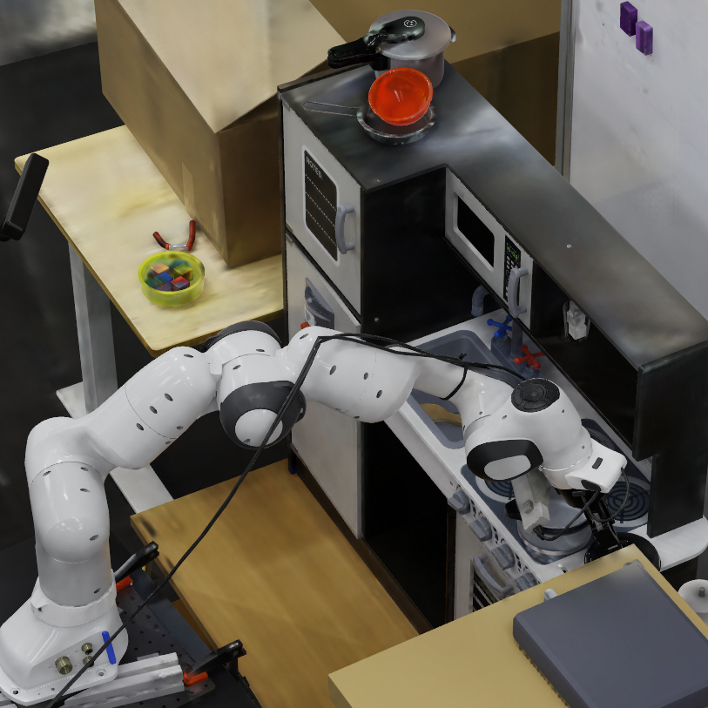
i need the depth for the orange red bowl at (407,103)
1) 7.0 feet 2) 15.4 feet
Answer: 2
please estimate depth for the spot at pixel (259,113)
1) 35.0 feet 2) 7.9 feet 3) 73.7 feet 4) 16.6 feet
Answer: 4
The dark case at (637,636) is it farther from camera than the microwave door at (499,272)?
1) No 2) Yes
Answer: 1
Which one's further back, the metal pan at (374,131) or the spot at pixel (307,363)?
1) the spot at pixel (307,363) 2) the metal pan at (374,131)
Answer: 2
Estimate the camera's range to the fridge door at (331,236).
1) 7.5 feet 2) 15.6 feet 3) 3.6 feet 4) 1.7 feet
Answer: 2
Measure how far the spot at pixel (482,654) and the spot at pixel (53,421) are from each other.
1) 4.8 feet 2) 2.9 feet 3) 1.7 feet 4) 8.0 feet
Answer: 2
